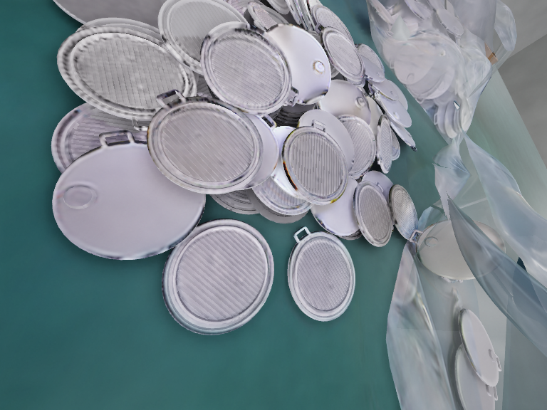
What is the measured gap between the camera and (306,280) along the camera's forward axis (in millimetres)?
79

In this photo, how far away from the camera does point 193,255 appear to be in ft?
0.205

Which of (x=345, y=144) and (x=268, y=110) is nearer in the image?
(x=268, y=110)

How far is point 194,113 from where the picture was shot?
66mm

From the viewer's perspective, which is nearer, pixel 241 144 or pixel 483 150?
pixel 241 144

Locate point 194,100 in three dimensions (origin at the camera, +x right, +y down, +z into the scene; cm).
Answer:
(-3.2, -4.2, 6.7)

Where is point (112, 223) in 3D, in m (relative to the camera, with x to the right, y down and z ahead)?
(-0.051, 0.006, 0.053)

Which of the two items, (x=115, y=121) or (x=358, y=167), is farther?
(x=358, y=167)

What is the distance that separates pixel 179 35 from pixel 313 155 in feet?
0.256

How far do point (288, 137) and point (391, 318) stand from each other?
4.53 inches

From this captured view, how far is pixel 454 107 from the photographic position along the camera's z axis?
0.205m

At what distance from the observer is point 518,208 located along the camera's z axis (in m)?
0.111

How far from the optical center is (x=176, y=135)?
0.061 meters

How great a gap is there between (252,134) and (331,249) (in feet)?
0.231

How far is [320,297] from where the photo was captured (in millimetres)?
80

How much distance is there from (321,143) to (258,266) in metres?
0.070

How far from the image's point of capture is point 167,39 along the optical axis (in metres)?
0.069

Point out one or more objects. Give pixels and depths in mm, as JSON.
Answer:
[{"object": "metal disc", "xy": [318, 295], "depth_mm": 79}]
